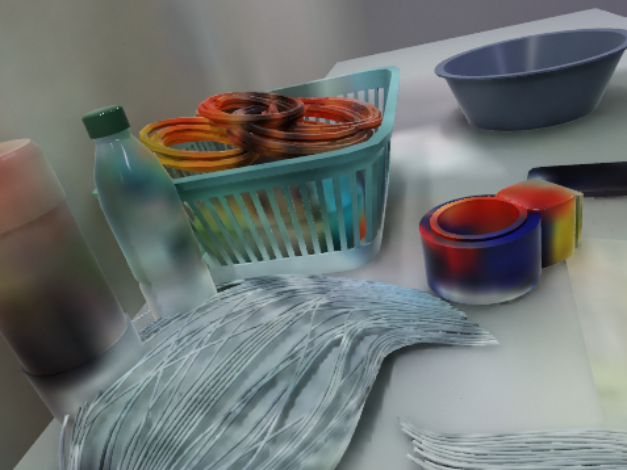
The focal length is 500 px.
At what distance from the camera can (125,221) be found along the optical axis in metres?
0.407

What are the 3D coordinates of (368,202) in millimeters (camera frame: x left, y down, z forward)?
(-52, -30, 469)

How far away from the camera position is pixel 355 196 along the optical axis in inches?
18.07

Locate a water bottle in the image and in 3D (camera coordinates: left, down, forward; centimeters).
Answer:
[139, 233], at (14.0, -0.1, 41.1)

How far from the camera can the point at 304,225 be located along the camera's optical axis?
20.30 inches

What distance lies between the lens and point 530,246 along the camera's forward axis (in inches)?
15.47

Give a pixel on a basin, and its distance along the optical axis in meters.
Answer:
(551, 92), 0.701 meters

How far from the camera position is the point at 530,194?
437mm

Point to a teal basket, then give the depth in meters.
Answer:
(245,179), 0.436 meters

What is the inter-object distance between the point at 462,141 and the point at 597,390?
541mm

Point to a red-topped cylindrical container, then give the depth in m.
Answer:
(3, 263), 0.315 m

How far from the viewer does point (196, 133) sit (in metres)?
0.600

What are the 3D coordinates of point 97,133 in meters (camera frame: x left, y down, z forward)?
(0.163, -0.077, 0.391)

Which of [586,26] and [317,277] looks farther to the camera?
[586,26]

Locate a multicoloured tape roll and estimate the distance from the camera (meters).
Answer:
(547, 233), 0.420 meters

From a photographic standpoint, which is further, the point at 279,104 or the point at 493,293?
the point at 279,104

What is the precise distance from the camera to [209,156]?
0.514 meters

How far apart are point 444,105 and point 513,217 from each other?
0.610m

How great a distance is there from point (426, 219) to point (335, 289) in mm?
103

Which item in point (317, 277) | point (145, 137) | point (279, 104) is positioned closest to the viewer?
point (317, 277)

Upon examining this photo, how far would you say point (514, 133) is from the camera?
0.762 meters

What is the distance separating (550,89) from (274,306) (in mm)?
524
